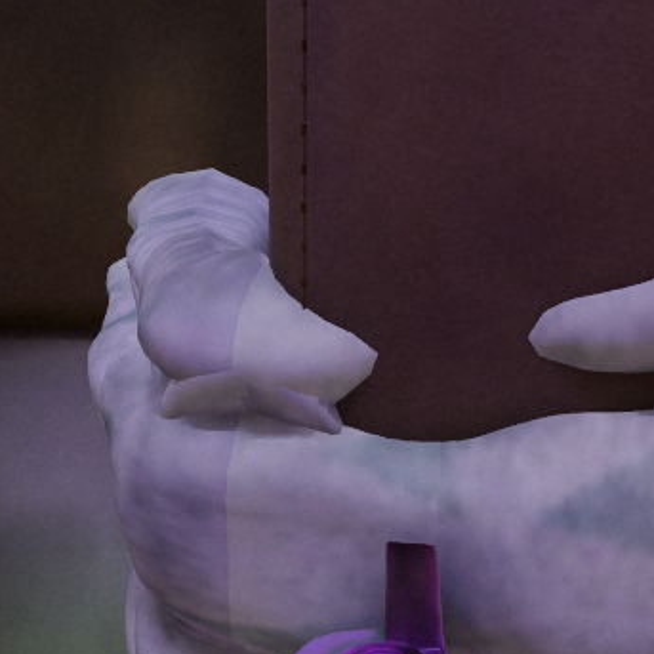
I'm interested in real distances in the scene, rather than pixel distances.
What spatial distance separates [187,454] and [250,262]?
0.031 m

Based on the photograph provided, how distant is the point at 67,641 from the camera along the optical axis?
0.303 m

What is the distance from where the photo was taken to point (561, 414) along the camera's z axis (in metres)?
0.152

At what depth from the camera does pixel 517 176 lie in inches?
5.48

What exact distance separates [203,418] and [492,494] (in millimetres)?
47

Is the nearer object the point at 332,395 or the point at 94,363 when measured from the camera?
the point at 332,395

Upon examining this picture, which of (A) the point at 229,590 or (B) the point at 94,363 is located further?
(B) the point at 94,363

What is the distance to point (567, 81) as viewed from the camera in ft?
0.440

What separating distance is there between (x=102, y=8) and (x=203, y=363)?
0.855ft

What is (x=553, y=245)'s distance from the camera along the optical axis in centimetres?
14.2

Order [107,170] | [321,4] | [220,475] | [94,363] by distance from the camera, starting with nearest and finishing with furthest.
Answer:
[321,4], [220,475], [94,363], [107,170]

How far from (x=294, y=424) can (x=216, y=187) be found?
11.5 centimetres

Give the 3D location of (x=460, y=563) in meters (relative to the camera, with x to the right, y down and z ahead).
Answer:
(0.020, 0.035, 0.151)

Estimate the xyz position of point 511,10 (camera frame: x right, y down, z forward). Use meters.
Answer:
(0.024, -0.041, 0.131)

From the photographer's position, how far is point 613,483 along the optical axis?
0.146m

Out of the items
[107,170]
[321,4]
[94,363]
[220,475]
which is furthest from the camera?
[107,170]

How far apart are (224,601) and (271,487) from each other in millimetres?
23

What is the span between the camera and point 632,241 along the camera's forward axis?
141 millimetres

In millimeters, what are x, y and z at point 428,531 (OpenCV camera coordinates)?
(15, 30, 152)

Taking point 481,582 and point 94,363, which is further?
point 94,363

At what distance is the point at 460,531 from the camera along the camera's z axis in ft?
0.491

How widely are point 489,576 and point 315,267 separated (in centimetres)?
5.2

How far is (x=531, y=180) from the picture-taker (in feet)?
0.457
